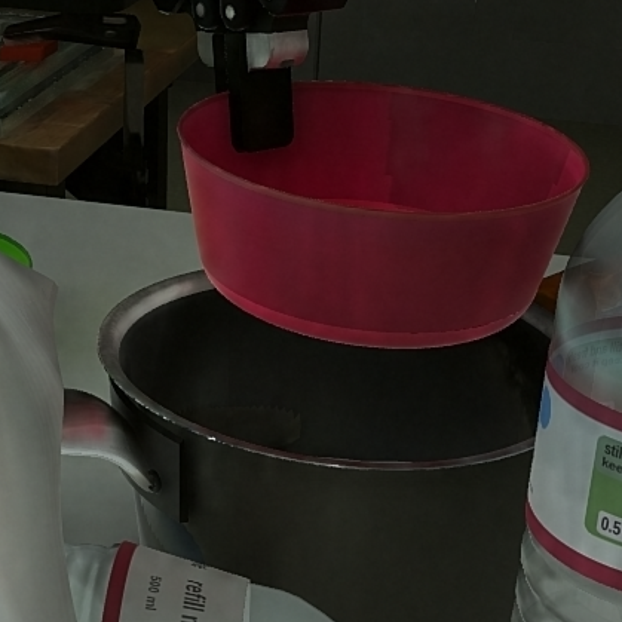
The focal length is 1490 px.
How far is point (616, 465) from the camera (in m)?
0.299
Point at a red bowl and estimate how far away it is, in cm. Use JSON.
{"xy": [371, 177], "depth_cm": 49.7}
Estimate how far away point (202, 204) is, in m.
0.420
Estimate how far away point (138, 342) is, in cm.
49.4
